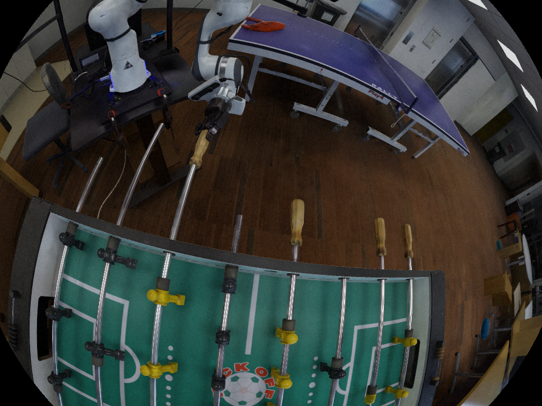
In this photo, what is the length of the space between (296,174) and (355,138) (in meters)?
0.977

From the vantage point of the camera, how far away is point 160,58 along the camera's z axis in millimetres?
750

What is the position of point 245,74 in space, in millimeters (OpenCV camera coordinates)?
(-296, -1481, 2039)

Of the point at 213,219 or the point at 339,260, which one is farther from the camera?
the point at 339,260

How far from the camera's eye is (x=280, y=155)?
167.0cm

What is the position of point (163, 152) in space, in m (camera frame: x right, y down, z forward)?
(-0.692, -0.325, 1.168)

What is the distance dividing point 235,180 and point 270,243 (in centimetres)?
51.9

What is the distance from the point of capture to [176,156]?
118.1 cm

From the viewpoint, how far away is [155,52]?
76.8 centimetres

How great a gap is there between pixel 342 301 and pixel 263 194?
1.087m

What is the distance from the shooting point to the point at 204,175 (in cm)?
141.9

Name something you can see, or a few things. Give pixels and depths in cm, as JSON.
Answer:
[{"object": "foosball rod", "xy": [228, 284], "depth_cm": 39.8}]

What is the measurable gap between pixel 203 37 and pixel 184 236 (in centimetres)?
109.9

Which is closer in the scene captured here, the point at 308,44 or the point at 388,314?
the point at 388,314

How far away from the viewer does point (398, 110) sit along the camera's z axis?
4.236 feet

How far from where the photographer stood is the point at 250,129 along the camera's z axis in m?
1.700

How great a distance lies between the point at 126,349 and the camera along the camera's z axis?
34.3cm

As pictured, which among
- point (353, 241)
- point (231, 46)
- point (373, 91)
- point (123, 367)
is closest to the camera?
point (123, 367)
